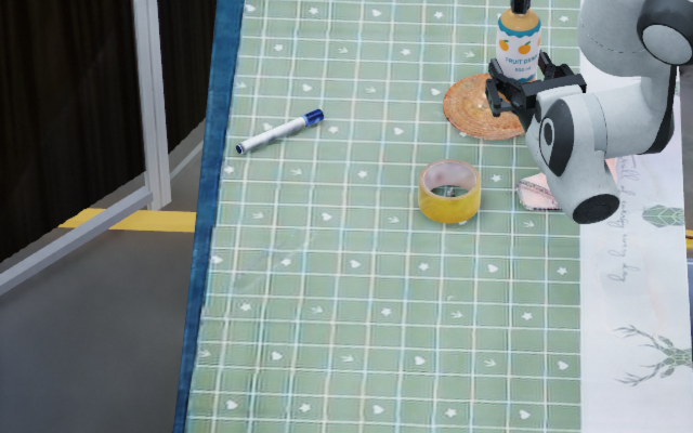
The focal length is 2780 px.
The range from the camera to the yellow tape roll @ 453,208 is 4.1 metres.
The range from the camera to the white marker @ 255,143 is 4.2 metres.
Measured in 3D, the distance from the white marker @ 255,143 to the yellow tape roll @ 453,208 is 0.3 metres.
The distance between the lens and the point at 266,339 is 3.9 metres.
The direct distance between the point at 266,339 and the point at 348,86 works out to 0.6 metres.
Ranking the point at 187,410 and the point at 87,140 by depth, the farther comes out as the point at 87,140.
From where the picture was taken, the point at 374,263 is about 4.0 metres away.
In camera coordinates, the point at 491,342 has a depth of 3.9 metres.
